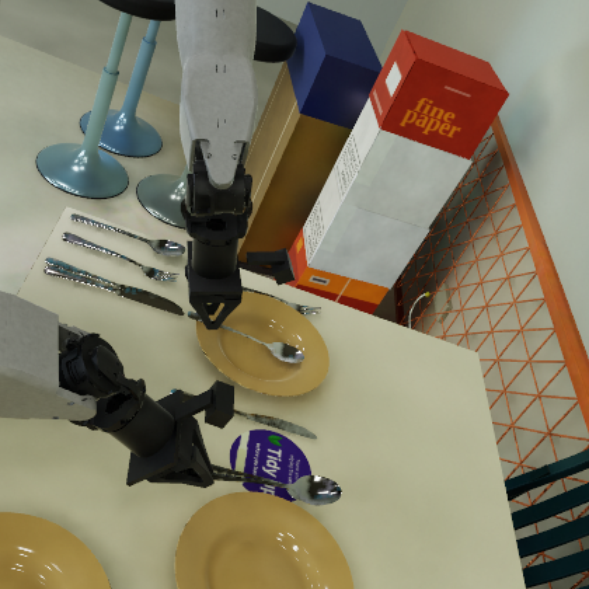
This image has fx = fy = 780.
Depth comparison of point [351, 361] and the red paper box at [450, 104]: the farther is the red paper box at [450, 104].
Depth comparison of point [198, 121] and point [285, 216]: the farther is point [285, 216].
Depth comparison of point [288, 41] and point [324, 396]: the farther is point [288, 41].
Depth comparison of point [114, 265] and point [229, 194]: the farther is point [114, 265].
